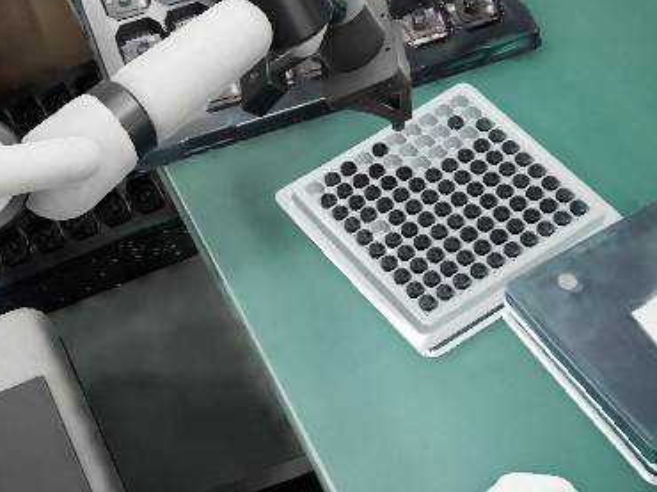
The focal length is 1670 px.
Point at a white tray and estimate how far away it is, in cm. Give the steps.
Location: (306, 192)
Edge pixels: (353, 283), (531, 138)
Size in the image = sqrt((531 - 353)**2 + (283 - 138)**2) = 230 px
Physical size ~ 21.3 cm
Depth = focal length * physical size / size in the image = 1670 * 21.3 / 230 = 154.7 cm
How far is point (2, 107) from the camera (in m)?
2.593
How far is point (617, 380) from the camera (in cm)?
131.8
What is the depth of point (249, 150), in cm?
157.7
